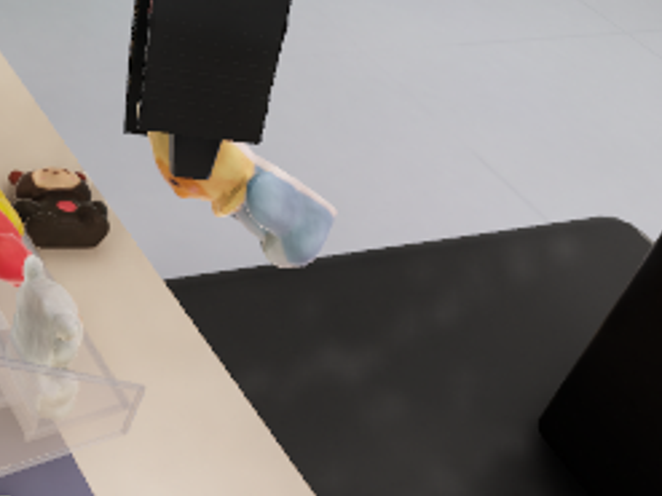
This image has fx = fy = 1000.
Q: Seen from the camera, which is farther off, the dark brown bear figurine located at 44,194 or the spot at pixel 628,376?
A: From the camera's viewpoint, the farther of the dark brown bear figurine located at 44,194 and the spot at pixel 628,376 is the spot at pixel 628,376.
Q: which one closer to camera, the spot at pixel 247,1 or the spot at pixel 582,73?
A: Measured from the camera, the closer of the spot at pixel 247,1 and the spot at pixel 582,73 is the spot at pixel 247,1.
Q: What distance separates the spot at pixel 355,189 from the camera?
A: By my estimate, the spot at pixel 355,189 is 1.380 m from the camera.
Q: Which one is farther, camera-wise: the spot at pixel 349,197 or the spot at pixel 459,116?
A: Of the spot at pixel 349,197 and the spot at pixel 459,116, the one farther from the camera is the spot at pixel 459,116.
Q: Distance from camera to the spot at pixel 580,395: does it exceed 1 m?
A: no
